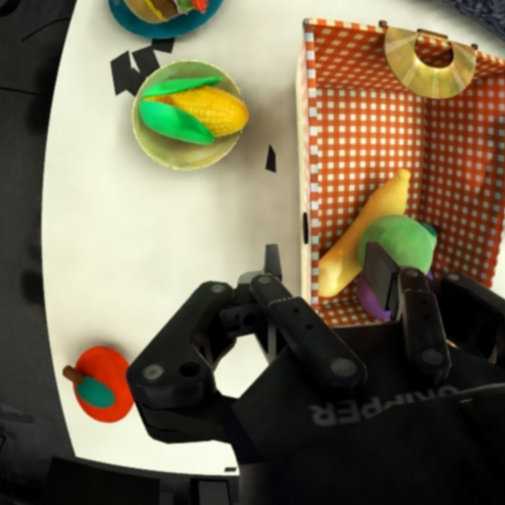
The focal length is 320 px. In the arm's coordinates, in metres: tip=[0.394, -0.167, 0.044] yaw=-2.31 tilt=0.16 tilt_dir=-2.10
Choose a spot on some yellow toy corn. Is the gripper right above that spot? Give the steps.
Yellow toy corn: pixel (189, 105)
Spot straight below the gripper: (276, 205)
Gap right in the image: about -0.069 m
Gap up in the image: about 0.086 m
Image right, in the arm's axes = (cos(yaw), sin(yaw)) = (cos(-2.31), sin(-2.31)) = (-0.674, -0.739)
Image up, in the arm's axes = (-sin(yaw), cos(yaw)) = (0.739, -0.674)
Move = gap right * image right + gap up * image up = -0.069 * (-0.674, -0.739) + 0.086 * (0.739, -0.674) = (0.110, -0.007) m
Goal = tip + move = (0.394, -0.167) + (0.110, -0.007) = (0.504, -0.174) m
Length of the move = sqrt(0.110^2 + (-0.007)^2) = 0.110 m
Lined up (within 0.02 m)? 0.110 >= 0.02, so no
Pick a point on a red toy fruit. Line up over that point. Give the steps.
Red toy fruit: pixel (112, 390)
Spot straight below the gripper: (276, 205)
Gap right in the image: about -0.168 m
Gap up in the image: about -0.149 m
Image right, in the arm's axes = (cos(yaw), sin(yaw)) = (cos(-2.31), sin(-2.31)) = (-0.674, -0.739)
Image up, in the arm's axes = (-sin(yaw), cos(yaw)) = (0.739, -0.674)
Move = gap right * image right + gap up * image up = -0.168 * (-0.674, -0.739) + (-0.149) * (0.739, -0.674) = (0.003, 0.225) m
Goal = tip + move = (0.394, -0.167) + (0.003, 0.225) = (0.397, 0.058) m
Length of the move = sqrt(0.003^2 + 0.225^2) = 0.225 m
Lined up before moving (within 0.02 m)? 0.225 >= 0.02, so no
